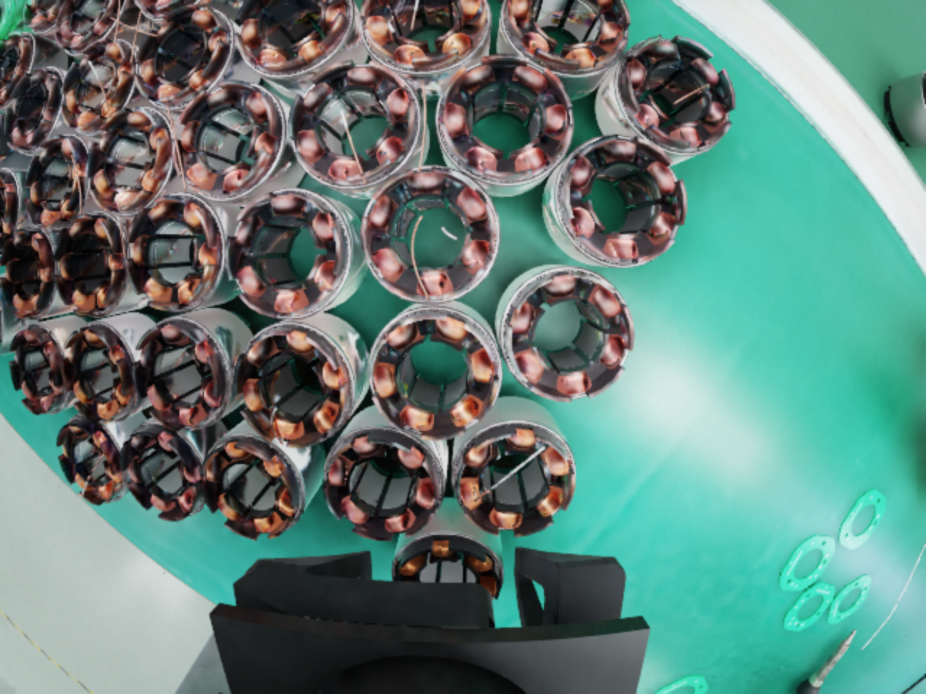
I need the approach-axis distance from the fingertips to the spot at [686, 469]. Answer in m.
Roughly 0.006 metres ahead of the tips.

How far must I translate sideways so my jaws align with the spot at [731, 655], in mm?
185 millimetres right to line up with the spot at [731, 655].

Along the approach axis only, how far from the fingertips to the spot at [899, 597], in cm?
Looks like 3.0 centimetres.

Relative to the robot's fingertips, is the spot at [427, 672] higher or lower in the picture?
In the picture, the spot at [427, 672] appears lower than the robot's fingertips.

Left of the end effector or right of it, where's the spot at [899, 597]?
Right, as far as I can tell.

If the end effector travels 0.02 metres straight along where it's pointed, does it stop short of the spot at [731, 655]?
yes

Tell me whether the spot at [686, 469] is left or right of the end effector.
From what I can see, right.

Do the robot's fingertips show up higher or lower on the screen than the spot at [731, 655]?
In the frame, the robot's fingertips appear higher than the spot at [731, 655].

